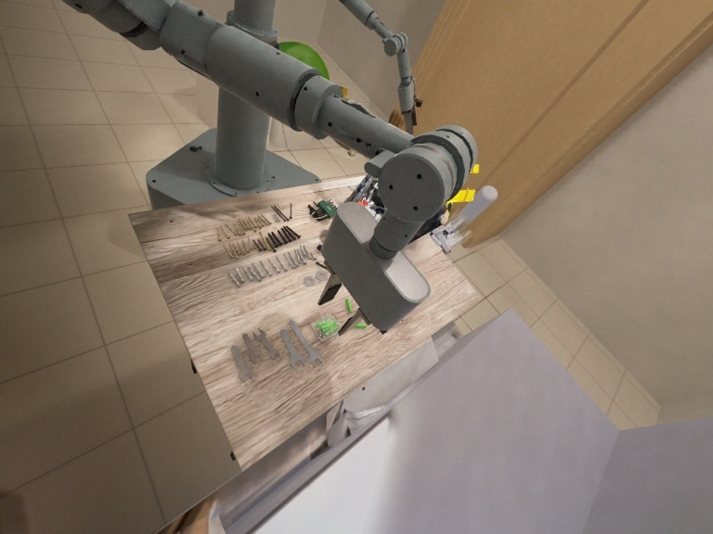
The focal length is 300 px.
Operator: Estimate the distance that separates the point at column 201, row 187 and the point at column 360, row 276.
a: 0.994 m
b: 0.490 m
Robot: a: 0.994 m
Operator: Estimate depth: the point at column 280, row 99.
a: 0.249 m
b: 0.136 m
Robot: a: 0.249 m
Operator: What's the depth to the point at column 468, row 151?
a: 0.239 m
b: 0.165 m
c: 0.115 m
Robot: a: 0.239 m
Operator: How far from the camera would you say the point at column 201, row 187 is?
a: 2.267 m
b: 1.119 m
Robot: b: 1.119 m
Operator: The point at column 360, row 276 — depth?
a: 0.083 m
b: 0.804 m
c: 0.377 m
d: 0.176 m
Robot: c: 0.377 m
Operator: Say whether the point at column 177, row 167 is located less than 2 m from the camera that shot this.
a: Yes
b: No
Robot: a: Yes
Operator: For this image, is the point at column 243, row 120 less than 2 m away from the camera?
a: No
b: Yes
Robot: b: Yes
